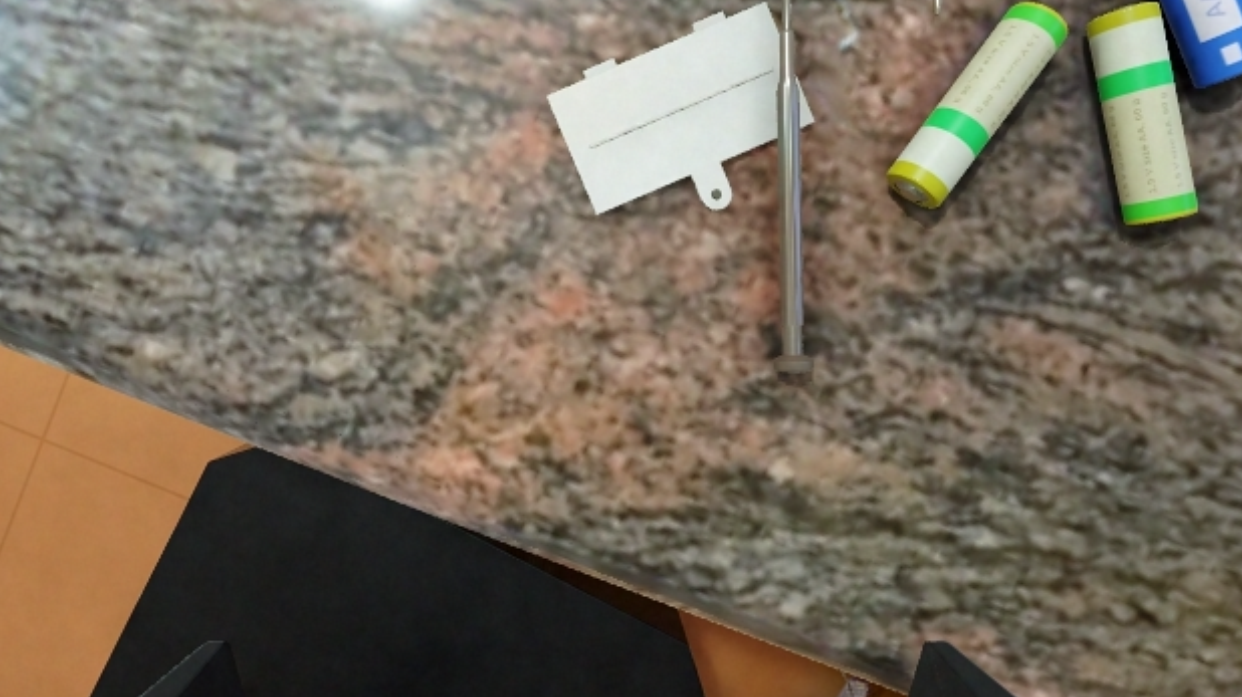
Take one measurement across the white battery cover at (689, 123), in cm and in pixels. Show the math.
Actual size ≈ 5.2 cm
Edges: (579, 171), (777, 86)
Size in pixels = √((777 - 579)² + (171 - 86)²) = 215 px
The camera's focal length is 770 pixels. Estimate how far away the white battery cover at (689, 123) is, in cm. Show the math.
Depth = focal length × actual size / size in pixels = 770 × 5.2 / 215 = 18.6 cm
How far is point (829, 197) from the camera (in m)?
0.190
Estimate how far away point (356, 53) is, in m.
0.190
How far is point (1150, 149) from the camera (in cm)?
17.6
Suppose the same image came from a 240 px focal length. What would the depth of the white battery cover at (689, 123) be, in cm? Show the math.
Depth = focal length × actual size / size in pixels = 240 × 5.2 / 215 = 5.8 cm
